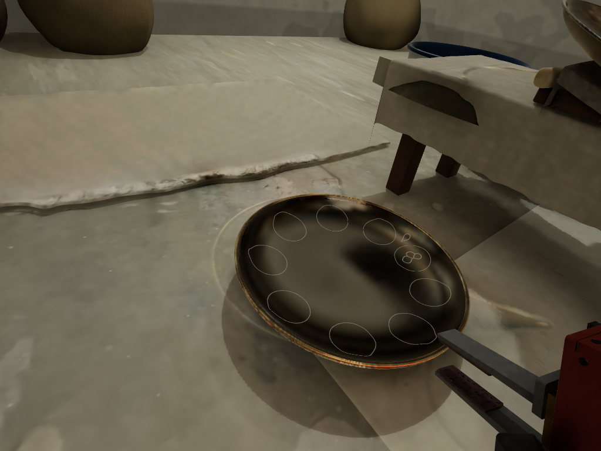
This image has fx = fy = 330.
distance from camera to the surface at (57, 2): 115.8cm
closer one (the surface at (568, 165), the beige cloth at pixel (118, 133)): the surface at (568, 165)
sensor-to-surface at (466, 59) distance: 69.7cm
